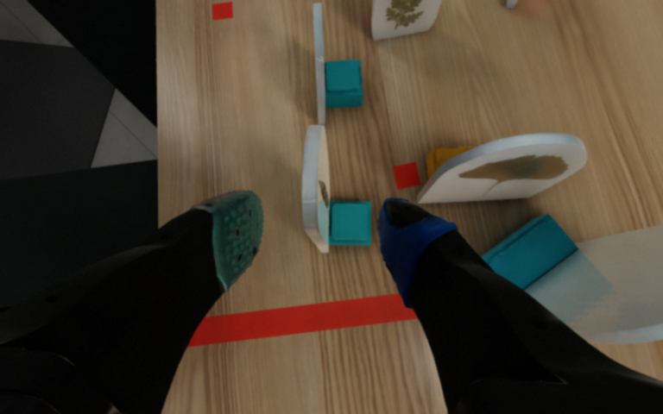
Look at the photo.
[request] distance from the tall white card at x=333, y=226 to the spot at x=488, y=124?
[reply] 15.9 cm
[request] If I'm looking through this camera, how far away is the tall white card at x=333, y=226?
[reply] 24.3 cm
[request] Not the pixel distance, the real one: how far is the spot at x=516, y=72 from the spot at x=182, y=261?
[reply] 31.4 cm
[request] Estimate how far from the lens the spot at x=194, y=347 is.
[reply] 25.3 cm
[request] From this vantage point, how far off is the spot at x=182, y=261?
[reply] 8.5 cm
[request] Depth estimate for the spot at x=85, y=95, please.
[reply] 115.7 cm
